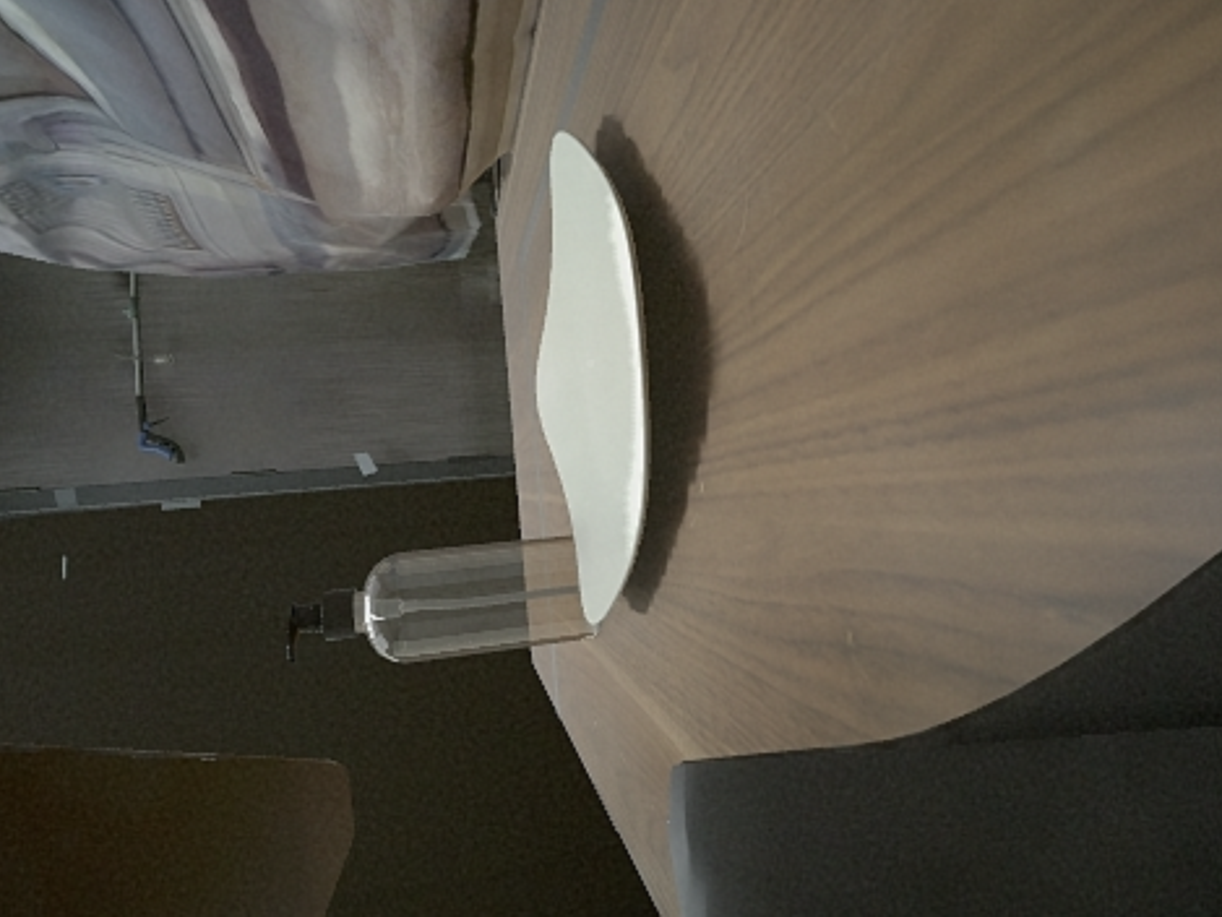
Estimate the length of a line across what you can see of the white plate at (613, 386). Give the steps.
True span ≈ 22.9 cm
Edges: (592, 154), (592, 624)
Apparent span = 624 − 154 = 470 px
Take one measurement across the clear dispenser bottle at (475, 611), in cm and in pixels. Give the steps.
True span ≈ 6.6 cm
Edges: (468, 547), (481, 653)
Apparent span = √((481 − 468)² + (653 − 547)²) = 107 px
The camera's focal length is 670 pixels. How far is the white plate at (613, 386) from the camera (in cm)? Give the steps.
Depth = focal length × true span / apparent span = 670 × 22.9 / 470 = 32.6 cm
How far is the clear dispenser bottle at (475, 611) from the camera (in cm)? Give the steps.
Depth = focal length × true span / apparent span = 670 × 6.6 / 107 = 41.3 cm
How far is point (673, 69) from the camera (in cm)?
24.5
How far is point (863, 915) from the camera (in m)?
0.035
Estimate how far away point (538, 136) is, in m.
0.536
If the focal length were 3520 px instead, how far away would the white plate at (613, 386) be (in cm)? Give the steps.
Depth = focal length × true span / apparent span = 3520 × 22.9 / 470 = 171.5 cm
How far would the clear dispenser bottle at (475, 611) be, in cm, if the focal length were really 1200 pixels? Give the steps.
Depth = focal length × true span / apparent span = 1200 × 6.6 / 107 = 74.0 cm
